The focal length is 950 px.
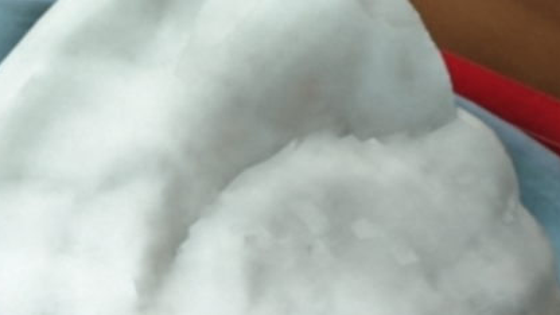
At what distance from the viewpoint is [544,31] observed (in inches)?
5.26

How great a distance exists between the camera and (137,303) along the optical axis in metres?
0.080

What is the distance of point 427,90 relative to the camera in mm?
83

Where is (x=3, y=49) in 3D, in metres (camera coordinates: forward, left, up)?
(0.088, 0.026, 0.010)

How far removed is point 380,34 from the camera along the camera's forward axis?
3.01 inches

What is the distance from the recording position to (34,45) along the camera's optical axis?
79mm

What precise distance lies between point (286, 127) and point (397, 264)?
0.057ft

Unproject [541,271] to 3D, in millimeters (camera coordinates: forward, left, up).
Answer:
(92, -25, -11)

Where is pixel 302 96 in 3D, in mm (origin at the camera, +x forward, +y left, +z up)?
(80, -2, 5)

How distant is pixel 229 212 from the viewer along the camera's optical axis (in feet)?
0.276

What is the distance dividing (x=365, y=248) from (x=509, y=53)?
55mm

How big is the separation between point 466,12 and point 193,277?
0.064 metres

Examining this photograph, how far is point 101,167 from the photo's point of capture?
3.10 inches

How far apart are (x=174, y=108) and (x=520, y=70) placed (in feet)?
0.223

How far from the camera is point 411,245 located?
87 millimetres

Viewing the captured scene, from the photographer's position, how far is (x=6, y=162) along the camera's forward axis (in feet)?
0.262
